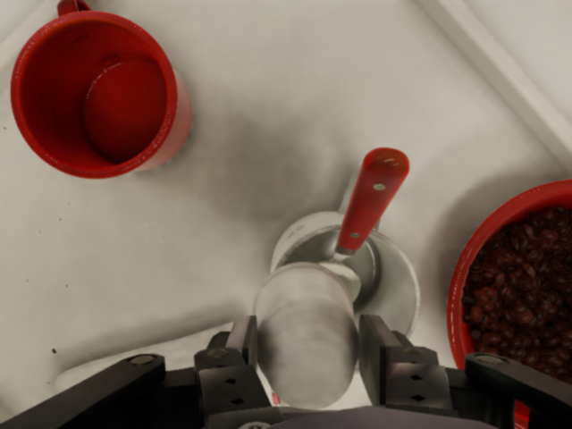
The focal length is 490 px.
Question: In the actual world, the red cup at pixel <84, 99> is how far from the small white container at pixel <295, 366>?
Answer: 0.274m

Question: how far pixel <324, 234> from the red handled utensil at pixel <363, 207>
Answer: 0.132m

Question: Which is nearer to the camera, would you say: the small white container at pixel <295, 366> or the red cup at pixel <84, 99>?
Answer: The small white container

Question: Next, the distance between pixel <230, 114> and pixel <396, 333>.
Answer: 0.230m

